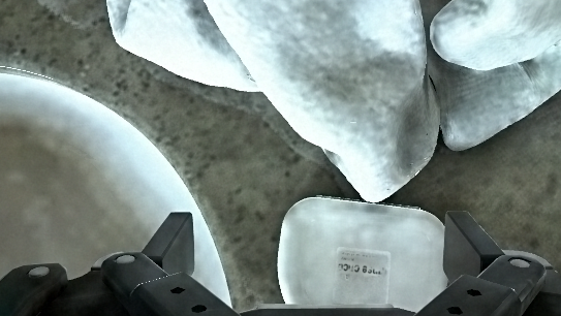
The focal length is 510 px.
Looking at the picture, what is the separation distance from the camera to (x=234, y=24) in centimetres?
19.5

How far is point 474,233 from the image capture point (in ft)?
0.493

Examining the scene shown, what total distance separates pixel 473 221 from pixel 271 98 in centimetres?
9.4

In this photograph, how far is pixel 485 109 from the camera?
0.249m

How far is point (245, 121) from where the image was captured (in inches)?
10.54

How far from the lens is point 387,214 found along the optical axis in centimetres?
23.8

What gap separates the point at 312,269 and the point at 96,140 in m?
0.191

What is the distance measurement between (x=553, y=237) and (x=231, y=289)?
0.549ft

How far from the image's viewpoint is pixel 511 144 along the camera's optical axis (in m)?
0.266

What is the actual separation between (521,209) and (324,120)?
12.7 cm

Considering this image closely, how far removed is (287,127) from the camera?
26.7cm

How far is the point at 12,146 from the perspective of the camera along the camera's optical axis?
0.394 meters

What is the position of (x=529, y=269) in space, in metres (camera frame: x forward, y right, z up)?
(0.123, 0.060, -0.027)

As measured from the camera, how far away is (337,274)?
23.7 centimetres

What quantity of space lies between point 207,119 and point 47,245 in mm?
209

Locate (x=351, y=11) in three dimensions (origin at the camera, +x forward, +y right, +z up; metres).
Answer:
(0.201, 0.029, 0.059)

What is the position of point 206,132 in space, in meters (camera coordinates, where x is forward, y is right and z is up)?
(0.267, -0.038, 0.014)
